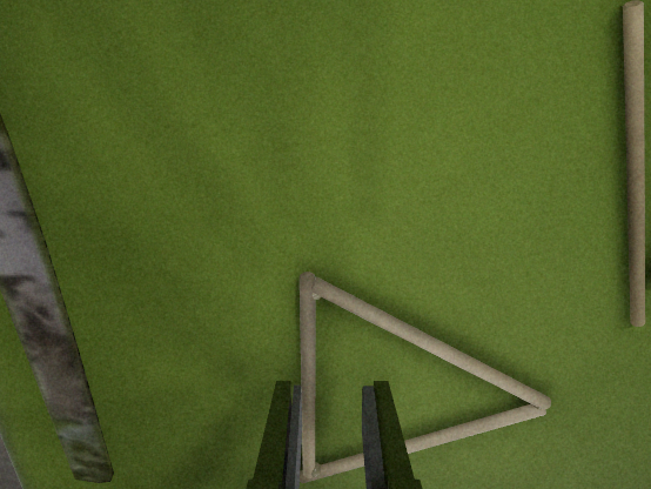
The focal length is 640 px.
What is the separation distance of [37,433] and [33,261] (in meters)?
0.089

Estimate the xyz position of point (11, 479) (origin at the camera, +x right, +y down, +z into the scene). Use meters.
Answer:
(-0.863, 0.644, 1.765)

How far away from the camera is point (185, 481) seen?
258 millimetres

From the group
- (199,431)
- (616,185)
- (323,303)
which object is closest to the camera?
(616,185)

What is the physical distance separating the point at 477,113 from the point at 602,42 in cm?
3.1

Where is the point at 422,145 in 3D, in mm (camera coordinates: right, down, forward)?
(25, -25, 163)

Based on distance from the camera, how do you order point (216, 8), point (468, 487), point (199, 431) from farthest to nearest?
1. point (468, 487)
2. point (199, 431)
3. point (216, 8)

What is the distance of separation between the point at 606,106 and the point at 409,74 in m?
0.049

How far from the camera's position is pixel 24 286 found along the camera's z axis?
192 mm

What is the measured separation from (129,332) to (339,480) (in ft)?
0.361

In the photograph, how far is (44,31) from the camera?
0.473ft

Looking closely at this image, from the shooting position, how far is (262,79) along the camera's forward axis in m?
0.152

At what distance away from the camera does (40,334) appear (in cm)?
20.5

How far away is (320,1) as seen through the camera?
0.461 feet

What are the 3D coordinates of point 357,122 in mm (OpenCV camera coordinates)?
(8, -30, 159)

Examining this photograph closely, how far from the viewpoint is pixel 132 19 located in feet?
0.467

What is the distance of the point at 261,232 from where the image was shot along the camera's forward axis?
180 millimetres

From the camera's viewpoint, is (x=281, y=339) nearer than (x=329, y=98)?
No

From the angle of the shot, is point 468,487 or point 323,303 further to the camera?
point 468,487

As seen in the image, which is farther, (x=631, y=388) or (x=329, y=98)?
(x=631, y=388)

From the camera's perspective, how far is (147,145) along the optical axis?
0.162m

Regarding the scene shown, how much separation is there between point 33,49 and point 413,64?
3.43 inches

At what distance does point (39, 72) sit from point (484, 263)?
5.02 inches
